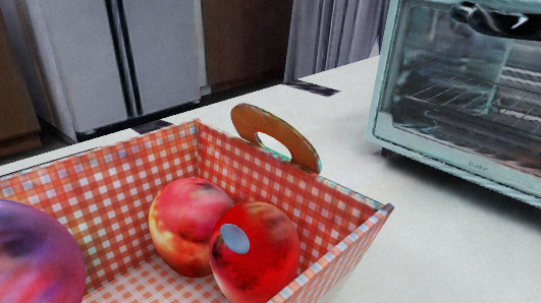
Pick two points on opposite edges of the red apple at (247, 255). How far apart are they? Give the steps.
Real span ≈ 6.1 cm
Edge pixels: (216, 281), (290, 220)
Span in pixels = √((290 − 216)² + (281 − 220)²) = 96 px
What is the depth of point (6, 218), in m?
0.146
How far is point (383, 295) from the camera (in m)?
0.285
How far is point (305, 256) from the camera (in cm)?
25.7
